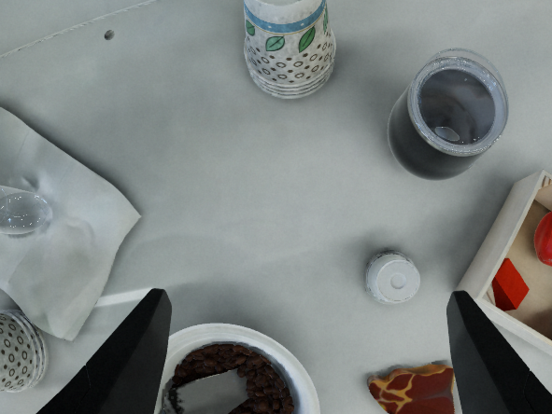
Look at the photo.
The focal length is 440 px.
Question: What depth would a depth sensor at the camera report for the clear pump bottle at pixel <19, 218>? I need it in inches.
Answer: 15.3 inches

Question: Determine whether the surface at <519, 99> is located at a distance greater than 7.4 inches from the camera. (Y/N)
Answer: Y

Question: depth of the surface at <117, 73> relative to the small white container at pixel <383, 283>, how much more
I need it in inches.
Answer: 4.1 inches

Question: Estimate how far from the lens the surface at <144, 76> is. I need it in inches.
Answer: 17.6 inches

